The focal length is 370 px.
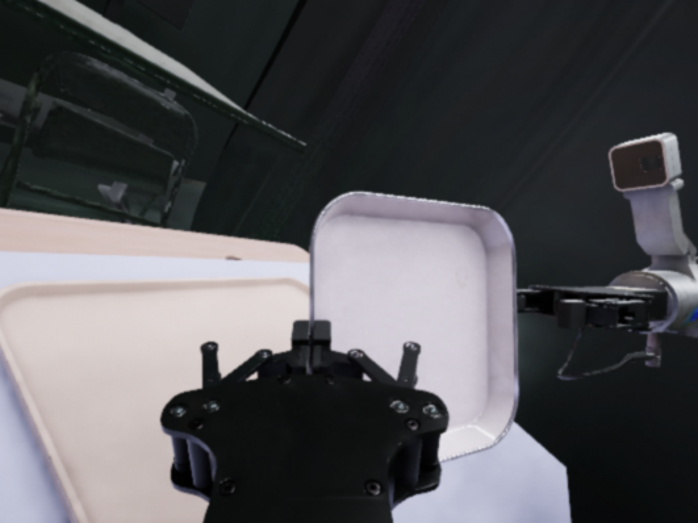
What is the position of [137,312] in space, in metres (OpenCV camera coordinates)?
(-0.182, 0.044, 0.309)

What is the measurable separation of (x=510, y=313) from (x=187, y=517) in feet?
0.756

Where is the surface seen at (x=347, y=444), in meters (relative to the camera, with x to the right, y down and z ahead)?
(0.000, 0.051, 0.104)

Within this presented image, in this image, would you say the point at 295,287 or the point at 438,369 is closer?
the point at 438,369

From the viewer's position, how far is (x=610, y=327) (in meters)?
0.257

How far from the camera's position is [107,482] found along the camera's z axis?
0.191 metres

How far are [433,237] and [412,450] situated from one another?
0.151 meters

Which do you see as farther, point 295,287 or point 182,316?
point 295,287

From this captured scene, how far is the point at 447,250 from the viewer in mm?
247

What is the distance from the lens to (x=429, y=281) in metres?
0.237

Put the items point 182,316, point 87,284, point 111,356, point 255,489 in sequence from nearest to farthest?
point 255,489 < point 111,356 < point 87,284 < point 182,316

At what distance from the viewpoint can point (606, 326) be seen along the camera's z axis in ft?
0.848

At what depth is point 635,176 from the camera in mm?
352

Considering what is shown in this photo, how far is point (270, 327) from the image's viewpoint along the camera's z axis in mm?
413

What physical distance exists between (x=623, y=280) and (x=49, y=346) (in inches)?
18.63

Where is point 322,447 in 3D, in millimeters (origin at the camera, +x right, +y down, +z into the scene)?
(-7, 52, 103)

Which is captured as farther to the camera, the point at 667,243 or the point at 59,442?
the point at 667,243

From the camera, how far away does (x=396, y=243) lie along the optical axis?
0.225 metres

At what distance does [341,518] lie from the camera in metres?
0.085

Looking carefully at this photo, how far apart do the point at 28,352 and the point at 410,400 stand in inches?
9.61

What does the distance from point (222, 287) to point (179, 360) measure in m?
0.137

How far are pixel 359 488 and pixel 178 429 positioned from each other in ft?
0.181

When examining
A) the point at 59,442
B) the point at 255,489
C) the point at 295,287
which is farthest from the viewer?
the point at 295,287
